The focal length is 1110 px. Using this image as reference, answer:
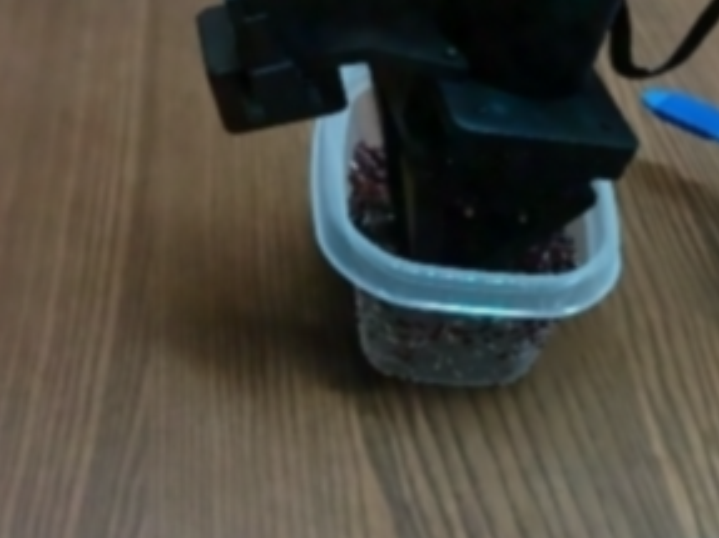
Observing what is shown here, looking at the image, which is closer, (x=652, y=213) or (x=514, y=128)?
(x=514, y=128)

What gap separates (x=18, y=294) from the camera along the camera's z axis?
0.47 m

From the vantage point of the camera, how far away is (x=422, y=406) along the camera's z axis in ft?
1.46

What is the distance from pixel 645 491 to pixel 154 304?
21.6 cm

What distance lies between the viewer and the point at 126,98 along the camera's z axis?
1.930 feet

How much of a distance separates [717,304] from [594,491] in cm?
14.4

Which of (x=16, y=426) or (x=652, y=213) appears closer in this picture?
(x=16, y=426)

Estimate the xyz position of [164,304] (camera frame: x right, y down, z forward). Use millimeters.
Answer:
(-80, 15, 477)

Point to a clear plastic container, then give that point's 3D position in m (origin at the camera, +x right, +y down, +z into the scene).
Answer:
[547,291], at (0.068, 0.008, 0.396)

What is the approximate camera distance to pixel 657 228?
1.826ft

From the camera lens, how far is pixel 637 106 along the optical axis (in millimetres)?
646

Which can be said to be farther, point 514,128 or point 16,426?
point 16,426

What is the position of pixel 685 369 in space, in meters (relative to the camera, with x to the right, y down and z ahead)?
(0.145, 0.044, 0.479)

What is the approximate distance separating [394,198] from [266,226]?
4.22 inches

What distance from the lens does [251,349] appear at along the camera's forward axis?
0.46 meters

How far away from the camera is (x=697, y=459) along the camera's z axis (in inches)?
17.25

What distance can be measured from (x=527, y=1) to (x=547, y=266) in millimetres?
124

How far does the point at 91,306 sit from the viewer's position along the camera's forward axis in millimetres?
472
